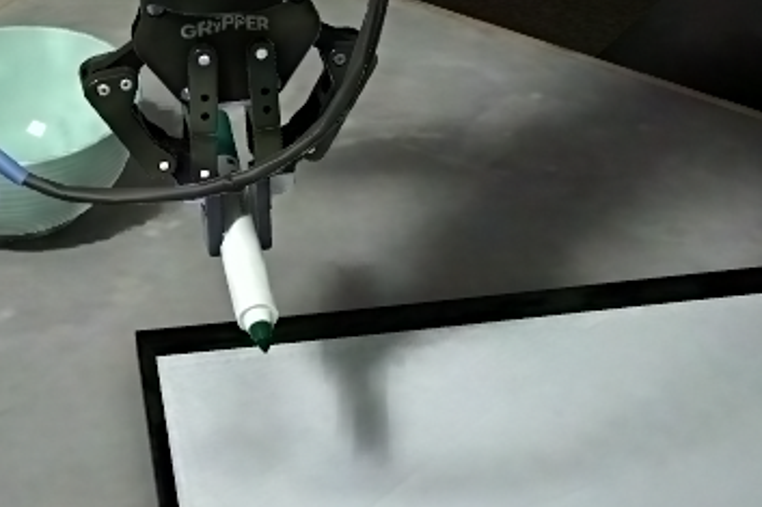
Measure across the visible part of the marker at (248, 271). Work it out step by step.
Physical size ≈ 1.9 cm
Endpoints: (226, 277), (267, 267)
Size in pixels = √((267 - 226)² + (277 - 267)²) = 42 px
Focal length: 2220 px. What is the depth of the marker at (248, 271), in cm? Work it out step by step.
Depth = focal length × physical size / size in pixels = 2220 × 1.9 / 42 = 100.4 cm
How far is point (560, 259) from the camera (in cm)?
121.3
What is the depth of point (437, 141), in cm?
132.0
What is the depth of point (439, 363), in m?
1.118
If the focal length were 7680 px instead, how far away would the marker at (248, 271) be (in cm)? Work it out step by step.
Depth = focal length × physical size / size in pixels = 7680 × 1.9 / 42 = 347.4 cm
